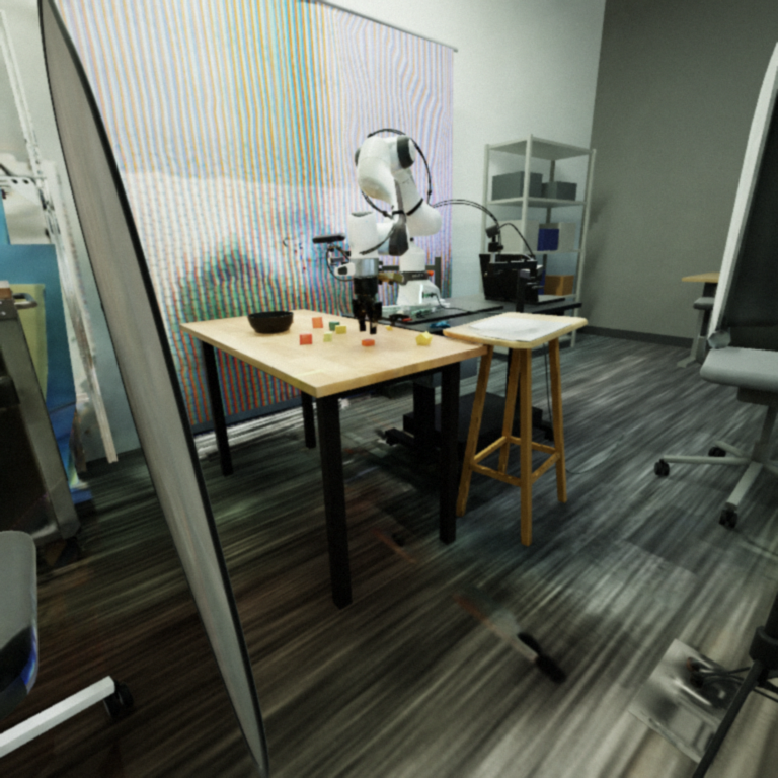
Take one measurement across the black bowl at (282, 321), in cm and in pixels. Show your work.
True size ≈ 15.5 cm
Edge pixels: (249, 322), (292, 322)
Size in pixels = 292 - 249 = 43 px
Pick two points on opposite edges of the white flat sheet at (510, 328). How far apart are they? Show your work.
True size ≈ 27.0 cm
Edge pixels: (471, 325), (552, 333)
Size in pixels = sqrt((552 - 471)^2 + (333 - 325)^2) = 81 px
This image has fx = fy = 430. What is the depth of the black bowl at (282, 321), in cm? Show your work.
Depth = focal length * true size / size in pixels = 430 * 15.5 / 43 = 155.0 cm
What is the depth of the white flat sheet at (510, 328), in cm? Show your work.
Depth = focal length * true size / size in pixels = 430 * 27.0 / 81 = 143.3 cm
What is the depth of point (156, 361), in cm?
61.4
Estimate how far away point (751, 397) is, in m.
1.60
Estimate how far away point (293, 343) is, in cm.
141.8
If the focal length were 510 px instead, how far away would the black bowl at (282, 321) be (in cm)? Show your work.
Depth = focal length * true size / size in pixels = 510 * 15.5 / 43 = 183.8 cm
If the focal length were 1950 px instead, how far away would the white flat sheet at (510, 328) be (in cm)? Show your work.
Depth = focal length * true size / size in pixels = 1950 * 27.0 / 81 = 650.0 cm
